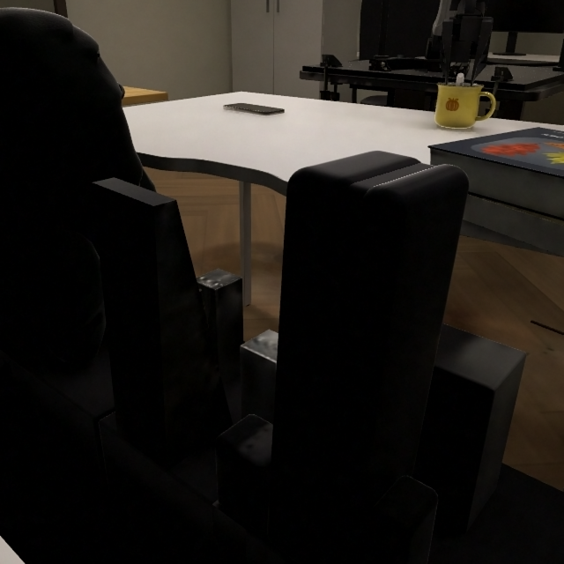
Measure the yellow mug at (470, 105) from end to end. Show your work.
Real size ≈ 12.0 cm
Opposite edges: (436, 105), (496, 105)
Apparent size = 496 - 436 = 60 px
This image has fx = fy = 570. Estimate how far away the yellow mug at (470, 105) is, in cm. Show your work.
Distance from the camera = focal length * real size / apparent size = 570 * 12.0 / 60 = 114.0 cm
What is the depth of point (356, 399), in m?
0.41
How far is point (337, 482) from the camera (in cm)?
44.6
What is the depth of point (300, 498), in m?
0.48
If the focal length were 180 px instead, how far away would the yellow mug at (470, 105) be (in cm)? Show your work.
Distance from the camera = focal length * real size / apparent size = 180 * 12.0 / 60 = 36.0 cm
